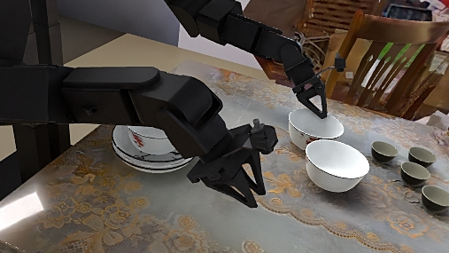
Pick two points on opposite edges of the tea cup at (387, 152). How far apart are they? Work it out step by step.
Real span ≈ 6.4 cm
Edge pixels: (371, 152), (398, 152)
Span in pixels = 398 - 371 = 27 px
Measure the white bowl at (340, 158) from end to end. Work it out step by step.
Real span ≈ 13.0 cm
Edge pixels: (306, 165), (369, 165)
Span in pixels = 369 - 306 = 63 px
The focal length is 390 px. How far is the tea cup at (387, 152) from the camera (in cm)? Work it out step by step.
Distance = focal length · real span / span in pixels = 390 · 6.4 / 27 = 92.4 cm
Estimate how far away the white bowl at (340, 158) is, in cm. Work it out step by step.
Distance = focal length · real span / span in pixels = 390 · 13.0 / 63 = 80.5 cm
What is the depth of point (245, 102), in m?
1.11
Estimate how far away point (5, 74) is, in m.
0.58
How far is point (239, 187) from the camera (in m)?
0.53
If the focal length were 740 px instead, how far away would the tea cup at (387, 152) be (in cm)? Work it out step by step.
Distance = focal length · real span / span in pixels = 740 · 6.4 / 27 = 175.4 cm
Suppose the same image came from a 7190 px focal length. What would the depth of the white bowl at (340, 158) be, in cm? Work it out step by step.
Distance = focal length · real span / span in pixels = 7190 · 13.0 / 63 = 1483.7 cm
